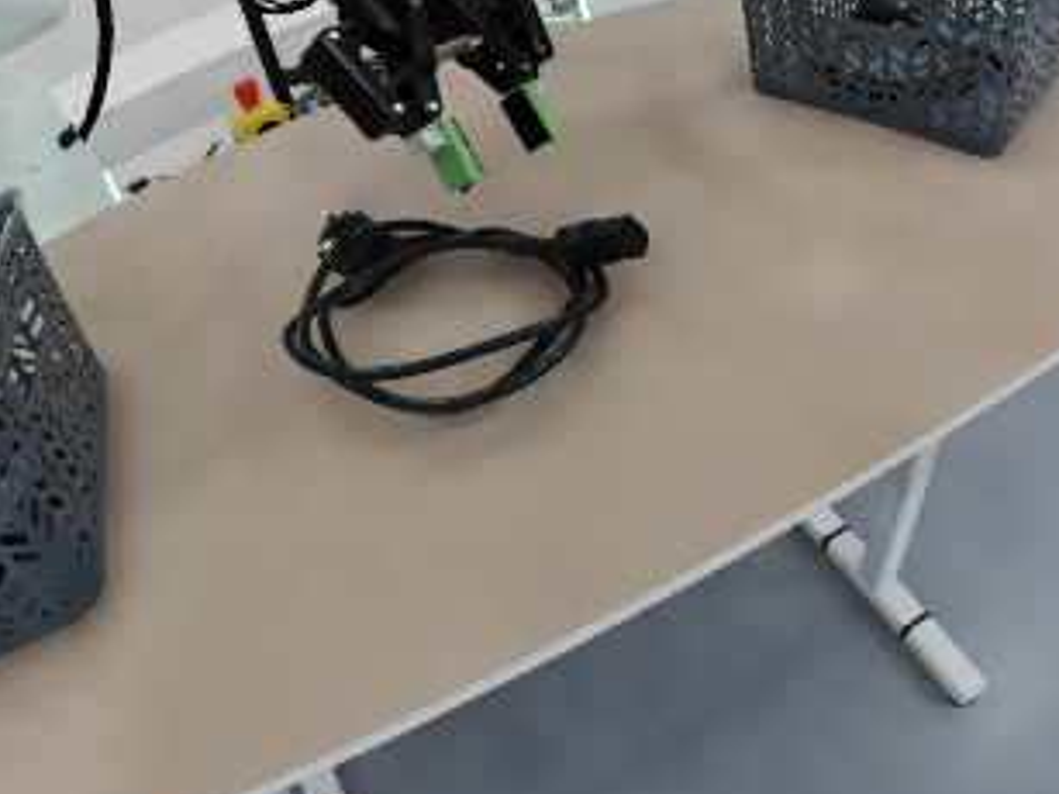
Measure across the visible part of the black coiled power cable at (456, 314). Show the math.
True size ~ 13.7 cm
Edges: (300, 312), (589, 316)
Size in pixels = sqrt((589 - 300)**2 + (316 - 312)**2) = 289 px
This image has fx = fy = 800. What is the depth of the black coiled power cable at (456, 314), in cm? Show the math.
Depth = focal length * true size / size in pixels = 800 * 13.7 / 289 = 37.9 cm
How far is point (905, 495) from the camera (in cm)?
99.0
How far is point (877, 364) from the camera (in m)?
0.326
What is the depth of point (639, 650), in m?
1.256
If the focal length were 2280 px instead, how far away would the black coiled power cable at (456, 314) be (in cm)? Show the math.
Depth = focal length * true size / size in pixels = 2280 * 13.7 / 289 = 108.1 cm
